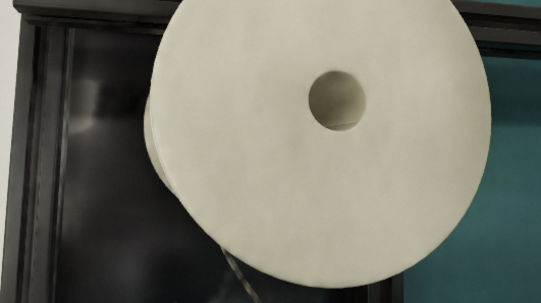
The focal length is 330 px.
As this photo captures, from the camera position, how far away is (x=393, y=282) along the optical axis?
0.620 ft

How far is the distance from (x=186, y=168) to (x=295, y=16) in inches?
2.06

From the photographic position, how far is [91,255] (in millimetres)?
148

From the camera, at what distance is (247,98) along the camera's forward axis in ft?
0.287

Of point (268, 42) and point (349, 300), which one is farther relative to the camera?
point (349, 300)

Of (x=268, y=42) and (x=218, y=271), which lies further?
(x=218, y=271)

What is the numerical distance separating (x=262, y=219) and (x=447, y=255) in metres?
0.168

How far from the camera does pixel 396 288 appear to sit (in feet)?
0.622

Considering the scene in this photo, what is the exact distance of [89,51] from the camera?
0.146 metres

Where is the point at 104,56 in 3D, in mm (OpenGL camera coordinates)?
(-85, 49, -149)

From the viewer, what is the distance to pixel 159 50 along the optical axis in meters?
0.078

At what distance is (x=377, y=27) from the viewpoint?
0.344ft

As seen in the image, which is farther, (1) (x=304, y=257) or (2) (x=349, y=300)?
(2) (x=349, y=300)

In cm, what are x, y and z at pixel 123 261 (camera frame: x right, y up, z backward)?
(-7.4, -5.5, -15.4)

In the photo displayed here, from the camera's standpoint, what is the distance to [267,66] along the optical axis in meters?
0.090

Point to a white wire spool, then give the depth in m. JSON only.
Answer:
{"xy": [296, 156], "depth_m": 0.093}

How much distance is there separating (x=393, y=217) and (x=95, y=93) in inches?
5.36

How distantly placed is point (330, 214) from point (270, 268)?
22 mm
